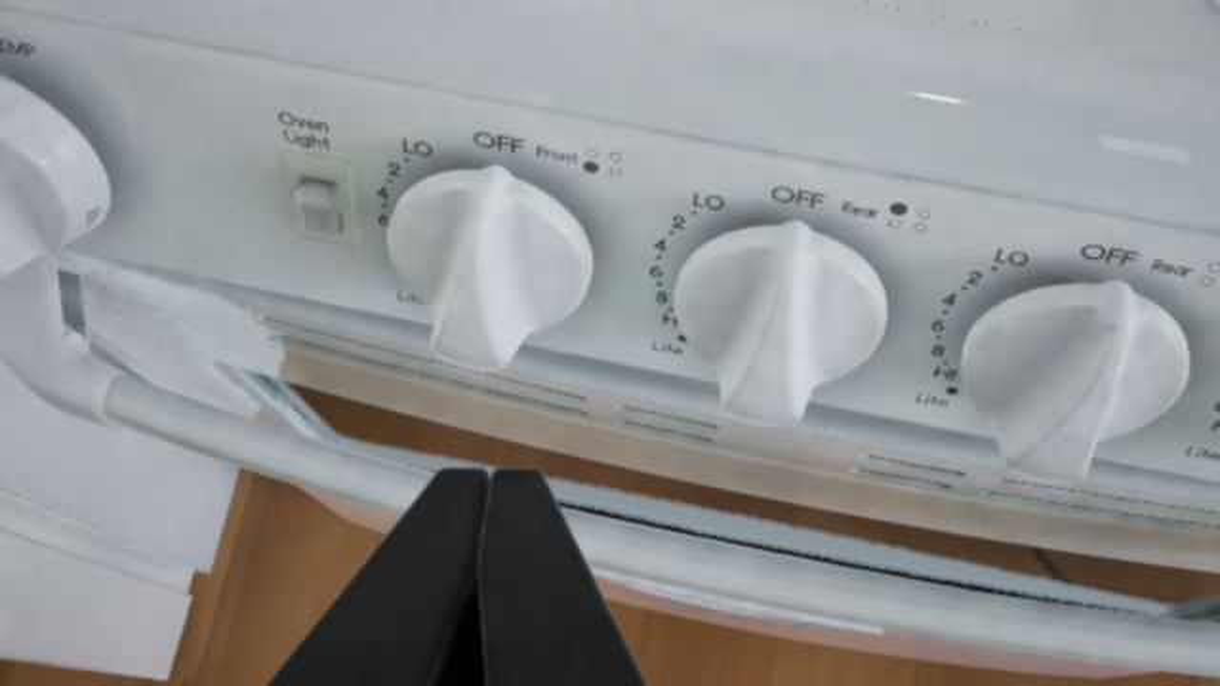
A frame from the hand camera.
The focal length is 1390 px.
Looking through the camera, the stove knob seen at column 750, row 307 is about thirty-two centimetres away.
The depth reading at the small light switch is thirty-four centimetres.
